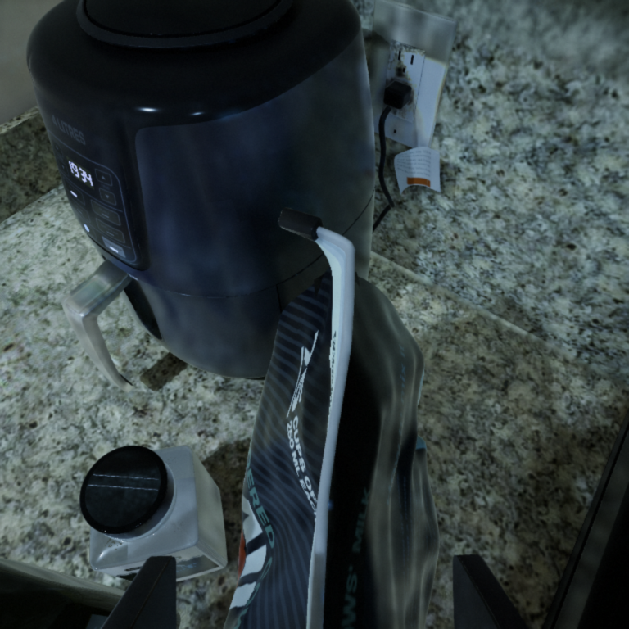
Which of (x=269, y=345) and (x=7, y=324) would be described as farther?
(x=7, y=324)

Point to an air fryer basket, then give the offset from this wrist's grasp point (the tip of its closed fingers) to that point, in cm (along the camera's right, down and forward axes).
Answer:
(225, 328), offset (-7.8, -5.6, 29.2)

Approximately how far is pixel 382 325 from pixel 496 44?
0.858ft

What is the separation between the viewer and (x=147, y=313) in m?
0.485

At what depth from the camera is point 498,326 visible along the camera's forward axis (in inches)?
22.17

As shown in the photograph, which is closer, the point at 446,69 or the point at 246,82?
the point at 246,82

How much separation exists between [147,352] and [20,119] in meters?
0.372

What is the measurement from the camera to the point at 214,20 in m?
0.295

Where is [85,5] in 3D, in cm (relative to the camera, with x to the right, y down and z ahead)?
(-15.6, -21.1, 32.2)

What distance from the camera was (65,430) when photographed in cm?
49.5

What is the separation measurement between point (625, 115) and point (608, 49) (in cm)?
4.9

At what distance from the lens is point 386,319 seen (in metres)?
0.271

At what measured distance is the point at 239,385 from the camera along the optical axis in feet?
1.713

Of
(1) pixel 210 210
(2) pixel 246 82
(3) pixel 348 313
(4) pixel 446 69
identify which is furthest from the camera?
(4) pixel 446 69

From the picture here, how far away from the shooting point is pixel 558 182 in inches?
16.18

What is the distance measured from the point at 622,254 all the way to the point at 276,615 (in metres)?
0.404

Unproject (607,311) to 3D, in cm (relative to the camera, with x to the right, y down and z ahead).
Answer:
(29.2, -0.3, 47.1)

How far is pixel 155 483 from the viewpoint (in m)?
0.300
